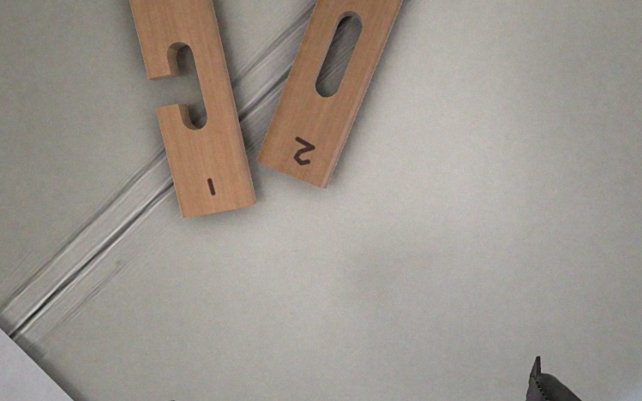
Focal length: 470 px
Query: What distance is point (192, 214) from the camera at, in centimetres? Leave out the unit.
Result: 17.8
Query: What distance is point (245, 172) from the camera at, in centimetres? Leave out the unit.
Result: 17.5
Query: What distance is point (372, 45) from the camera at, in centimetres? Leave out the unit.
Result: 16.2
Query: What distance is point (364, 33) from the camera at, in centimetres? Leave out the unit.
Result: 16.1
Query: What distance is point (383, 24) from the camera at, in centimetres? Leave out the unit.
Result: 16.0
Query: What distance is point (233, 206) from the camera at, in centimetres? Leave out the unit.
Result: 17.6
